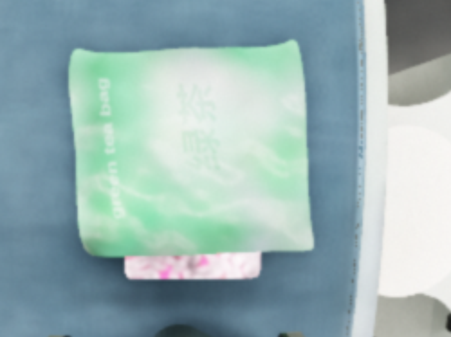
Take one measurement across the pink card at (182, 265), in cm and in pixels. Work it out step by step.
True size ≈ 5.6 cm
Edge pixels: (126, 265), (259, 265)
Apparent size = 259 − 126 = 133 px
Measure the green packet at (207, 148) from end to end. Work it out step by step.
True size ≈ 9.4 cm
Edge pixels: (76, 155), (306, 144)
Apparent size = √((306 − 76)² + (155 − 144)²) = 230 px
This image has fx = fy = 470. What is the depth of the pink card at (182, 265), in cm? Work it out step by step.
Depth = focal length × true size ÷ apparent size = 470 × 5.6 ÷ 133 = 19.8 cm
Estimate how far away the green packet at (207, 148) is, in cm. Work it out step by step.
Depth = focal length × true size ÷ apparent size = 470 × 9.4 ÷ 230 = 19.2 cm
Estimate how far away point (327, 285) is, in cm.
19.7
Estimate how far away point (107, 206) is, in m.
0.188
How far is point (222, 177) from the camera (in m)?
0.188
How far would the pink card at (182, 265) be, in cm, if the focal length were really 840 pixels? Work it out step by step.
Depth = focal length × true size ÷ apparent size = 840 × 5.6 ÷ 133 = 35.4 cm
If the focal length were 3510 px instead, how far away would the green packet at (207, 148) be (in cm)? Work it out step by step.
Depth = focal length × true size ÷ apparent size = 3510 × 9.4 ÷ 230 = 143.5 cm
